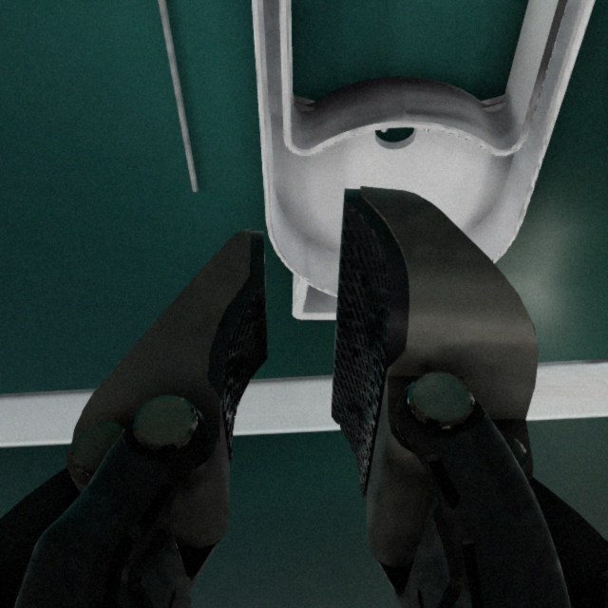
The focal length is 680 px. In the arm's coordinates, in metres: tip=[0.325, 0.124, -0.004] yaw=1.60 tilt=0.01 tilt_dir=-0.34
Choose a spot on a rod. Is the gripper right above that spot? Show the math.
Rod: pixel (165, 21)
Spot straight below the gripper: (303, 155)
Error right in the image ~ -0.029 m
Error up in the image ~ 0.023 m
Image right, in the arm's axes = (cos(yaw), sin(yaw)) = (cos(1.60), sin(1.60)) = (-0.029, 1.000)
Image up, in the arm's axes = (-sin(yaw), cos(yaw)) = (-1.000, -0.029)
Move = error right * image right + error up * image up = -0.029 * (-0.029, 1.000) + 0.023 * (-1.000, -0.029) = (-0.022, -0.030) m
Goal = tip + move = (0.325, 0.124) + (-0.022, -0.030) = (0.303, 0.094) m
Distance to move = sqrt((-0.022)**2 + (-0.030)**2) = 0.037 m
Lined up (within 0.02 m)? 0.037 >= 0.02, so no
